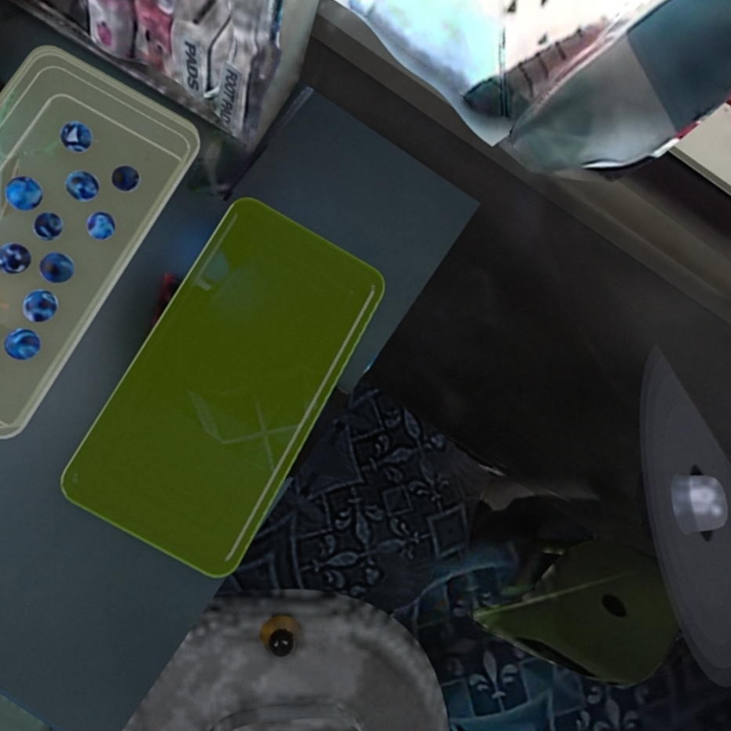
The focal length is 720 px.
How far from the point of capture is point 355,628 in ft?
3.72

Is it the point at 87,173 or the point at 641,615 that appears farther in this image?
the point at 641,615

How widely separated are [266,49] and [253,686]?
35.49 inches

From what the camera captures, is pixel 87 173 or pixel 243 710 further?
pixel 243 710

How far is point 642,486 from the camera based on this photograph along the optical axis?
0.82 meters

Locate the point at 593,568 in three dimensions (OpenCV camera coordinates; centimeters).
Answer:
(38.5, 34.6, 124.5)

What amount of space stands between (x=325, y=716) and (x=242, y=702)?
0.13 metres

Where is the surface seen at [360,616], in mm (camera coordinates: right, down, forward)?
(-10, 402, 1151)

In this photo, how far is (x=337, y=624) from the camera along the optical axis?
44.41 inches

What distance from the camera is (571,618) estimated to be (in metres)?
1.22

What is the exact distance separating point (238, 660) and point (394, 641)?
24.8 cm

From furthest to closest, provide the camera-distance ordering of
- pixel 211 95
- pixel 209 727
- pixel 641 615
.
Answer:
pixel 641 615 → pixel 209 727 → pixel 211 95

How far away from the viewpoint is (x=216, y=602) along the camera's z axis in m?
1.15

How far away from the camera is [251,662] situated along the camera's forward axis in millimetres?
1078

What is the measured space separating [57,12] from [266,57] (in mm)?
260

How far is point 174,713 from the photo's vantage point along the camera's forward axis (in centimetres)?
103.9

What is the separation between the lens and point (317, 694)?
108.9cm

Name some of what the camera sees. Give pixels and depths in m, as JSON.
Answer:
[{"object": "green lid", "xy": [269, 285], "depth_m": 0.657}, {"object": "blue ball", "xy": [27, 200], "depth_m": 0.607}]
